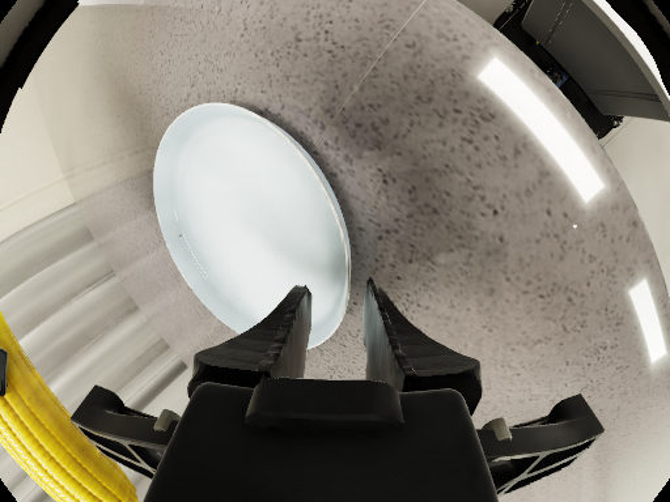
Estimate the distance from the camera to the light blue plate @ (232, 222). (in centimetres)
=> 17.5 cm.
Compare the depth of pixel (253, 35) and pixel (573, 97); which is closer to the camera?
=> Pixel (253, 35).
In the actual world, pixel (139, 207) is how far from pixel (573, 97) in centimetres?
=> 95.6 cm.
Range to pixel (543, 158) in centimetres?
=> 8.2 cm.
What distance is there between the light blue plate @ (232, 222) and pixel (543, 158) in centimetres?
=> 17.6 cm.
